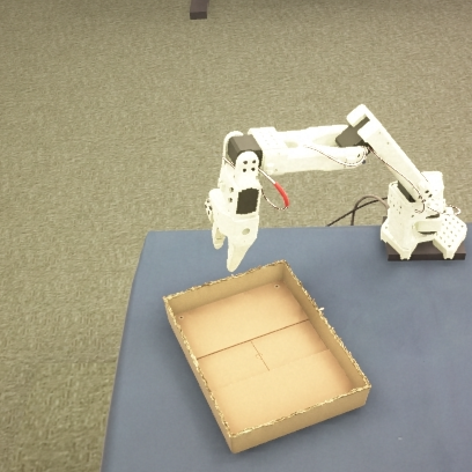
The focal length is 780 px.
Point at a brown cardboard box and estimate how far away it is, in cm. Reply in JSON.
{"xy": [297, 378], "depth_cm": 91.0}
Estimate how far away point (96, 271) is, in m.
2.159
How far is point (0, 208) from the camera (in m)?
2.399
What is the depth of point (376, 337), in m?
0.953
